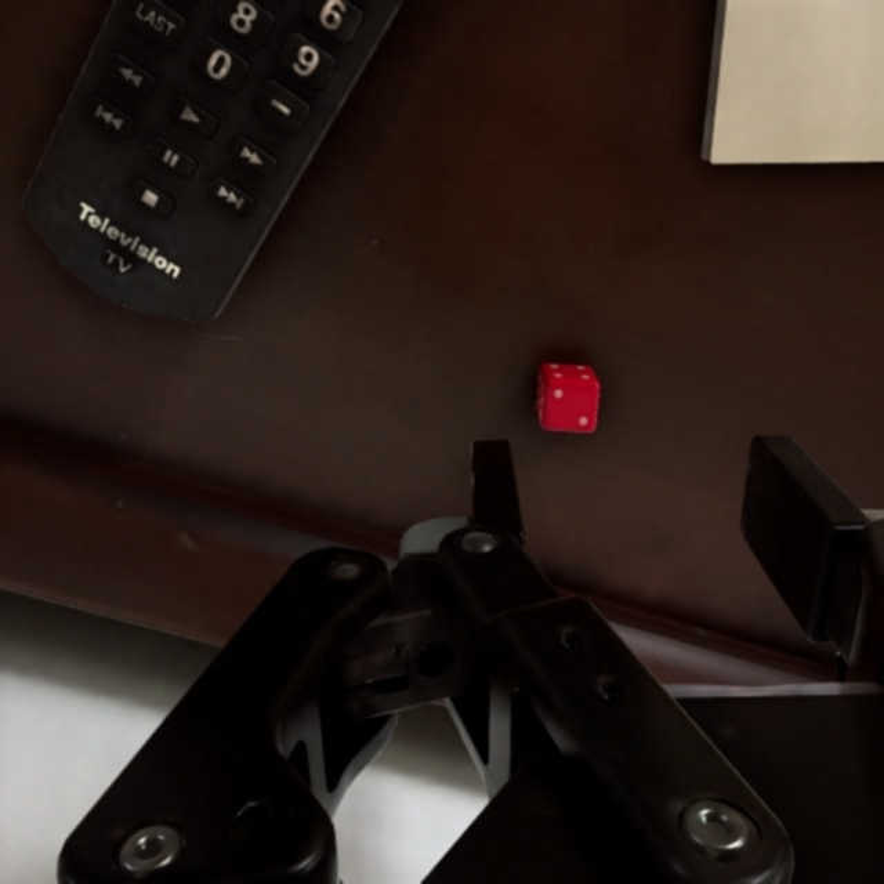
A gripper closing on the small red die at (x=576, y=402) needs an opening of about 0.016 m.
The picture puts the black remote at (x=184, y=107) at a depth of 0.188 m.
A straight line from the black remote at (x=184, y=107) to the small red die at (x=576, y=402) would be 0.115 m long.
